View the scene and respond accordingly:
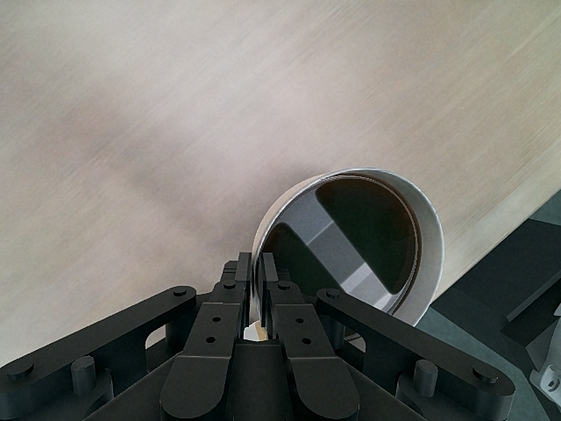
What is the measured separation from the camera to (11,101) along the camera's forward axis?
16.3cm

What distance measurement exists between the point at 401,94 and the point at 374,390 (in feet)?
0.739

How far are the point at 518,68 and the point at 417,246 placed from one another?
199 mm

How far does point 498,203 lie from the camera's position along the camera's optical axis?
0.943ft

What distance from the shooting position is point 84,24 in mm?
165

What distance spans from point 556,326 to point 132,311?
0.408 metres

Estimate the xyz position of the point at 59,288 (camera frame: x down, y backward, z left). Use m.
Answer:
(0.056, -0.193, 0.158)

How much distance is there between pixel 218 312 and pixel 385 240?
4.97 inches

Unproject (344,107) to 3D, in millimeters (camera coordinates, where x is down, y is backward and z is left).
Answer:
(-79, -223, -49)

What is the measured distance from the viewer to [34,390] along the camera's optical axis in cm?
6.2

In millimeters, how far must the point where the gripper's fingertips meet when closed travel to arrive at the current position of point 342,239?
56

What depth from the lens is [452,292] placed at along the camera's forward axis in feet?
1.343

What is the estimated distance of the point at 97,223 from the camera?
0.191 meters

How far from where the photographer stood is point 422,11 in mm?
224

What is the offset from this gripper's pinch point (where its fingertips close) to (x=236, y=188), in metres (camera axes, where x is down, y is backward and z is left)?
(-0.051, -0.062, 0.020)

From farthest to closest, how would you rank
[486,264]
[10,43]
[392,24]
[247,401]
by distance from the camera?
[486,264]
[392,24]
[10,43]
[247,401]

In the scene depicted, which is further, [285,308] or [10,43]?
[10,43]

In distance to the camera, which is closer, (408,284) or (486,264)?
(408,284)

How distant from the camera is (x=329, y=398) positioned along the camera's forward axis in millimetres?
55

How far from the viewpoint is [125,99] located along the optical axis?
18.0 cm

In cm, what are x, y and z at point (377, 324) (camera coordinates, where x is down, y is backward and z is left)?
(3.6, -9.4, -3.1)

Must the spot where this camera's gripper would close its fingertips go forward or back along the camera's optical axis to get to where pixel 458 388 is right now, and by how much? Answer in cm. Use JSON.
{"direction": "back", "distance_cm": 7.7}

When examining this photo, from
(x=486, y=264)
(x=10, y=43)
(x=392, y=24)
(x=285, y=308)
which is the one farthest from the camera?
(x=486, y=264)

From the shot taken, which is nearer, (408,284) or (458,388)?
(458,388)

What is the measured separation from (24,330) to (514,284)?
0.482 meters

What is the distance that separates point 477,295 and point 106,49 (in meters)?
0.449

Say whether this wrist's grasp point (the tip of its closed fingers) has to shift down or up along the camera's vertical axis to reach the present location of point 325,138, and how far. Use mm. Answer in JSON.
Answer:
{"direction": "up", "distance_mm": 90}
